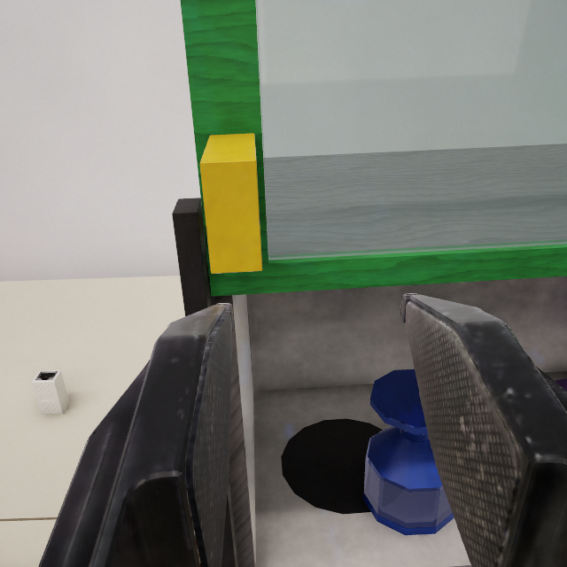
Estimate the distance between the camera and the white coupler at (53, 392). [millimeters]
The z-distance from the camera to the white coupler at (53, 392) is 452mm.
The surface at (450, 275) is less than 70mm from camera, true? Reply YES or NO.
NO
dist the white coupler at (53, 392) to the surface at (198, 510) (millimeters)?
The surface at (198, 510) lies at a distance from the white coupler at (53, 392) of about 439mm.
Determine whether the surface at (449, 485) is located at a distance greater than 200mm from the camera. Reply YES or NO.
NO
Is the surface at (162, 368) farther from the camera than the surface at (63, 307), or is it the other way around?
Comparing the surface at (63, 307) and the surface at (162, 368), the more distant object is the surface at (63, 307).
